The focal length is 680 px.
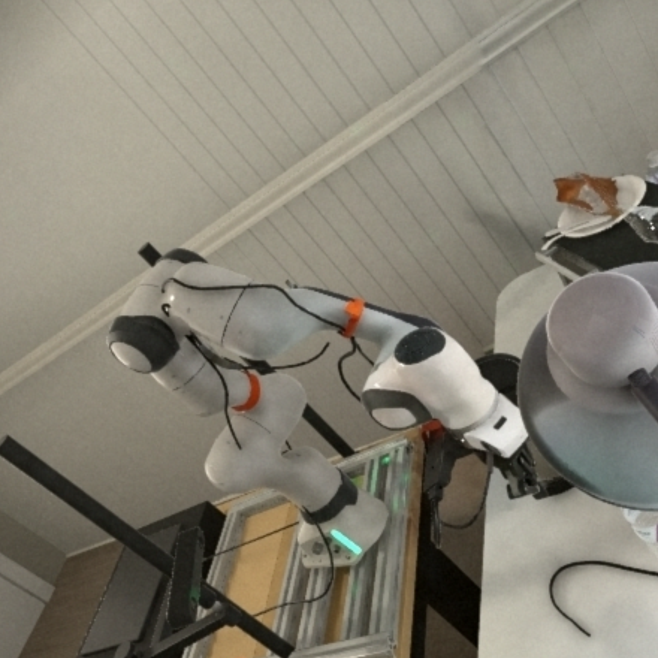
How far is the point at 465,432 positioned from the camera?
931mm

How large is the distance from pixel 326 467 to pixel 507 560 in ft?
1.233

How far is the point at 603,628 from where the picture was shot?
0.983 m

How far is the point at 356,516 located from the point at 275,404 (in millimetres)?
301

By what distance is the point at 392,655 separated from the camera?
1.188 m

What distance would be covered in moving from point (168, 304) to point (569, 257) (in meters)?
0.823

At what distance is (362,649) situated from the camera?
120.3cm

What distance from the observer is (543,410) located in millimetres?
536

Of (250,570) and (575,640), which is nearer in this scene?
(575,640)

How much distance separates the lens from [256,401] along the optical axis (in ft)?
3.995

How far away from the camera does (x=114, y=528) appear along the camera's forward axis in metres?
1.112

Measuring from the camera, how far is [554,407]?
1.729 feet

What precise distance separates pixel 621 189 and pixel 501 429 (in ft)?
2.424

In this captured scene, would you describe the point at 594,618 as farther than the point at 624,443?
Yes

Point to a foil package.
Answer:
(575, 189)

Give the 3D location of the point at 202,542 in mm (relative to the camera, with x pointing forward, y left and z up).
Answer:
(999, 191, -322)

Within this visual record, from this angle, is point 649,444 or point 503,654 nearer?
point 649,444

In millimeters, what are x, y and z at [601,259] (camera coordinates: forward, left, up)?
(1287, -505, 126)
